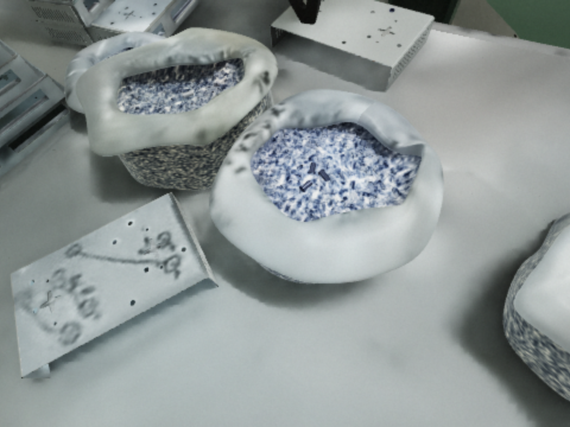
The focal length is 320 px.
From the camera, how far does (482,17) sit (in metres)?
0.892

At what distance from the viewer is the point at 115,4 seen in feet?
1.231

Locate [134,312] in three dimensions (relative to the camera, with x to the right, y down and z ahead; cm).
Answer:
(-10.0, 6.6, 20.4)

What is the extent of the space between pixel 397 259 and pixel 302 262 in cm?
5.1

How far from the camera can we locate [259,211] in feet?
0.634

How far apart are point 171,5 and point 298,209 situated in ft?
1.066

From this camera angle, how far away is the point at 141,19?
14.00 inches

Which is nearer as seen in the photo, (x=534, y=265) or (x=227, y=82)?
(x=534, y=265)

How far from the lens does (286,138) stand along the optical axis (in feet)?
0.757

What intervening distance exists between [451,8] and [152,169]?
660mm

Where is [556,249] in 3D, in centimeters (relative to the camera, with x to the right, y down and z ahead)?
(13.9, 1.9, 18.2)

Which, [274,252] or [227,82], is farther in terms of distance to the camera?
[227,82]

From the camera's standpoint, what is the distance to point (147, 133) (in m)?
0.208

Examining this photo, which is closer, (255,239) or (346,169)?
(255,239)

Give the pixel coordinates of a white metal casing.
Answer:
(392,27)

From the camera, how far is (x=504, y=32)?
36.28 inches

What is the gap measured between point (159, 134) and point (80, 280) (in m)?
0.120

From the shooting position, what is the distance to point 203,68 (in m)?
0.259
